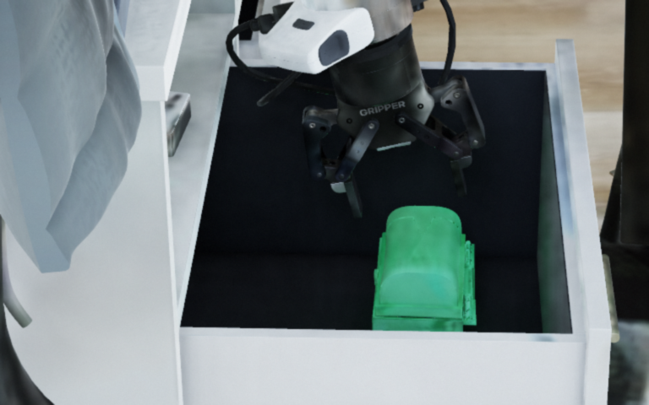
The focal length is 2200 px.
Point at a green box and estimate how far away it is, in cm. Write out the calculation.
Position in the image: (423, 246)
Opposite edges: (376, 267), (474, 269)
Apparent size = √((474 - 376)² + (269 - 267)²) = 98 px
Actual size ≈ 8.9 cm
Depth = focal length · actual size / apparent size = 2200 · 8.9 / 98 = 199.8 cm
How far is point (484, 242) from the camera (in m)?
2.079
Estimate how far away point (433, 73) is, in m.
1.999
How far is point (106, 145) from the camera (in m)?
0.952
